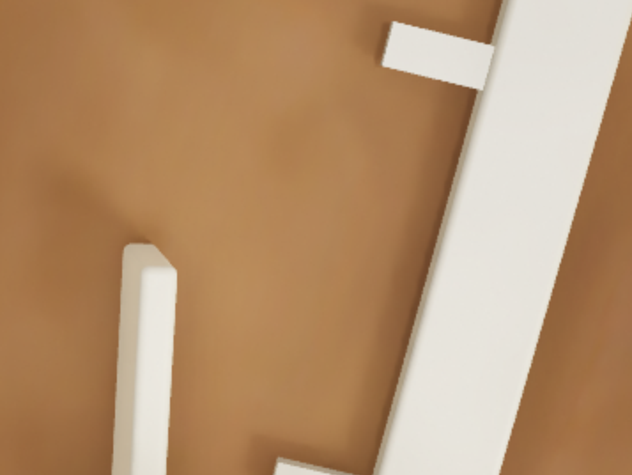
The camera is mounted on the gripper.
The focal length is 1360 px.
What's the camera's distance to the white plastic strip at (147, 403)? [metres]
0.123 metres
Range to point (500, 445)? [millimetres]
135 millimetres
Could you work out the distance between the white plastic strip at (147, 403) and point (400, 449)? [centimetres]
2.7 centimetres
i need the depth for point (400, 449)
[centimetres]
13.4 centimetres
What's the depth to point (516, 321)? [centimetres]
13.3 centimetres
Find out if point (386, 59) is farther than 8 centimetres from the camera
Yes
